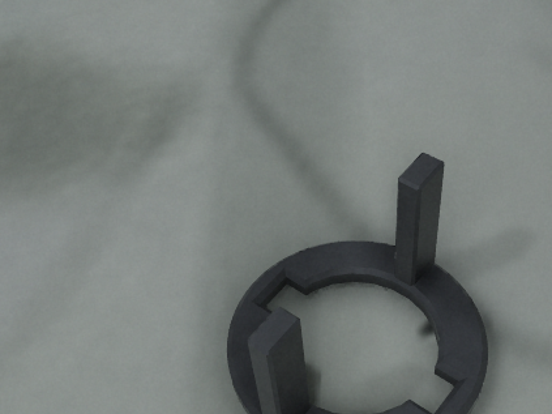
**Out of the surface at (440, 344) and the surface at (424, 73), which one is the farther away?
Options: the surface at (440, 344) | the surface at (424, 73)**
the surface at (424, 73)

**Out of the surface at (512, 37) and the surface at (149, 220), which one is the farther away?
Options: the surface at (512, 37) | the surface at (149, 220)**
the surface at (512, 37)

**Give me the depth of the surface at (343, 94).
Options: 22 centimetres | 45 centimetres | 5 centimetres | 11 centimetres**
22 centimetres

**Give me the range from the camera to the surface at (180, 82).
Options: 37 centimetres | 14 centimetres | 23 centimetres**
23 centimetres

